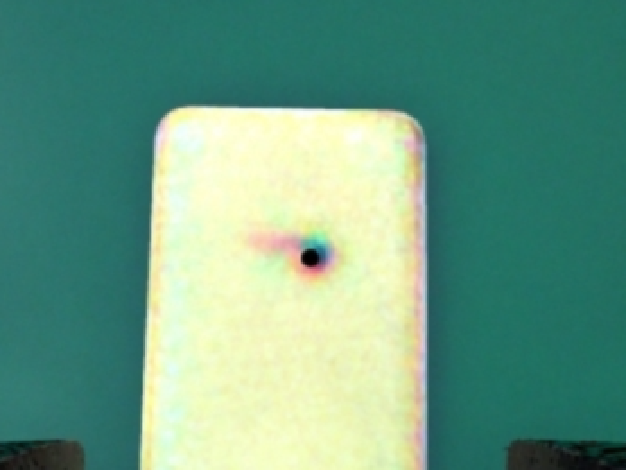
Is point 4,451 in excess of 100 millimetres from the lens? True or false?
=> true
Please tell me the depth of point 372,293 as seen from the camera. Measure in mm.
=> Roughly 165 millimetres.
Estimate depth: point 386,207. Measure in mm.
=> 168 millimetres from the camera.
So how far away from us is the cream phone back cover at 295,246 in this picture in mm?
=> Approximately 166 millimetres.
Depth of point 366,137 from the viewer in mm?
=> It's about 169 millimetres away.
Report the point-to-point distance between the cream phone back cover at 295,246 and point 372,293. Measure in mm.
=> Roughly 16 millimetres in a straight line.
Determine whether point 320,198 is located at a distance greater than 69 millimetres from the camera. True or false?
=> true
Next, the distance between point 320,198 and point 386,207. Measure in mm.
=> It comes to 12 millimetres.
